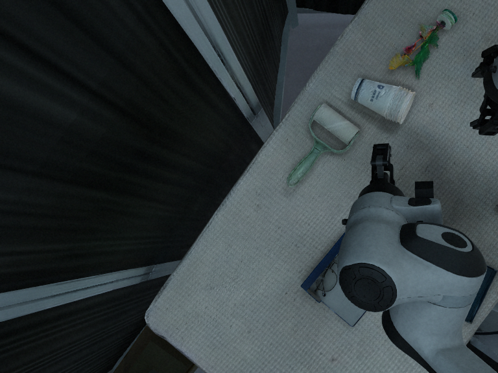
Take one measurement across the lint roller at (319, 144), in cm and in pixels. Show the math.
Actual size ≈ 19.4 cm
Endpoints: (290, 187), (341, 115)
Size in the image = √((341 − 290)² + (187 − 115)²) = 88 px
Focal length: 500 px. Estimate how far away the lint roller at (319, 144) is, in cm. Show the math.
Distance from the camera = focal length × actual size / size in the image = 500 × 19.4 / 88 = 110.2 cm
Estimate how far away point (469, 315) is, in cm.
104.7
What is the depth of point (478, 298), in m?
1.048
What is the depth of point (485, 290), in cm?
104.9
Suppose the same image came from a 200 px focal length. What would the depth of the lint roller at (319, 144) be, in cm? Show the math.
Distance from the camera = focal length × actual size / size in the image = 200 × 19.4 / 88 = 44.1 cm
